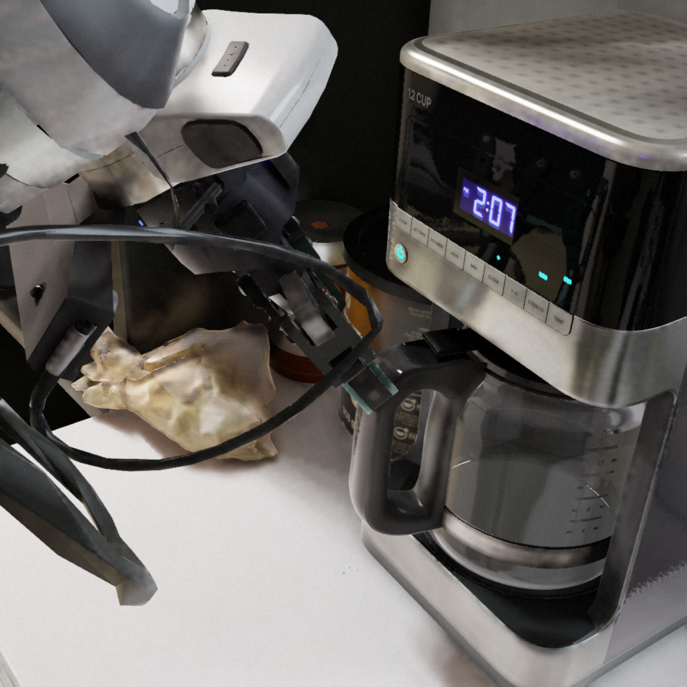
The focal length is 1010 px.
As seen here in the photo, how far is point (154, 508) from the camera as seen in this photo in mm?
760

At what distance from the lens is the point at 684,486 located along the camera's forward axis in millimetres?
586

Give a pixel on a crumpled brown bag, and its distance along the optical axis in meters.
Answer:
(219,387), 0.809 meters

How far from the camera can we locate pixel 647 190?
44.4 centimetres

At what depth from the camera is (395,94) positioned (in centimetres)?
92.8

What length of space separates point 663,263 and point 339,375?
16.5 cm

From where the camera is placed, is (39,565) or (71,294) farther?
(39,565)

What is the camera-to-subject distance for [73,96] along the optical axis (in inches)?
11.97

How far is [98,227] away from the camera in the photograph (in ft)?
1.176

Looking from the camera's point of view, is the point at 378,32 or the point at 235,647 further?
the point at 378,32

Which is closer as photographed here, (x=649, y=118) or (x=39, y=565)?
(x=649, y=118)

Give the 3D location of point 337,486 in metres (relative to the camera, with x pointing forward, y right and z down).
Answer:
(0.794, -0.004, 0.113)

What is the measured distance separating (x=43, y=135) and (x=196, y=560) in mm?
461

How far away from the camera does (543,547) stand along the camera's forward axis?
61.6cm

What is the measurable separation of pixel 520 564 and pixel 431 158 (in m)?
0.258

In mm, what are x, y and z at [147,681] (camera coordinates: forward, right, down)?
(625, -122, 210)

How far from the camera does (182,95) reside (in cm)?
40.3

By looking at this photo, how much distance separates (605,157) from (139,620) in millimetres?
424
